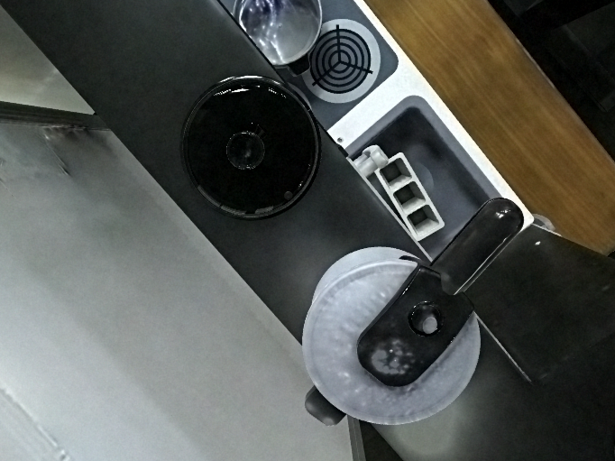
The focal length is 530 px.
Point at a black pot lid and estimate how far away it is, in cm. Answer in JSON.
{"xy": [270, 164], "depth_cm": 43.6}
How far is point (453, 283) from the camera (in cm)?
36.3
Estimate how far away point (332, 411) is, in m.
0.416
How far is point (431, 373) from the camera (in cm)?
38.5
